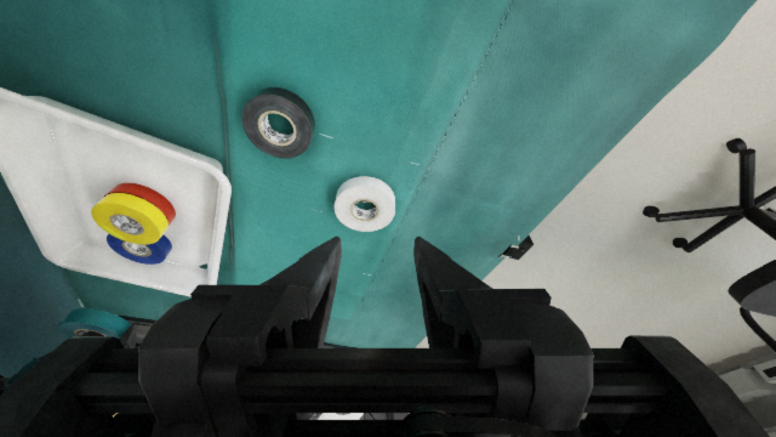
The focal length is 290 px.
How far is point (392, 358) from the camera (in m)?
0.068
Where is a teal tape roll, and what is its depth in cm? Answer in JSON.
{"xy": [109, 324], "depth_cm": 36.3}
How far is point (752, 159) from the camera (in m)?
1.083
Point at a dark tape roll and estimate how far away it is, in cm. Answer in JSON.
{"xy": [301, 130], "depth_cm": 28.4}
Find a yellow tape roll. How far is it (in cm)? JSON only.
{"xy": [150, 217], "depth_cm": 35.8}
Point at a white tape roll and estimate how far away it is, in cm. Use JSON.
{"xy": [383, 216], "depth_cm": 36.4}
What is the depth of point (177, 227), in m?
0.421
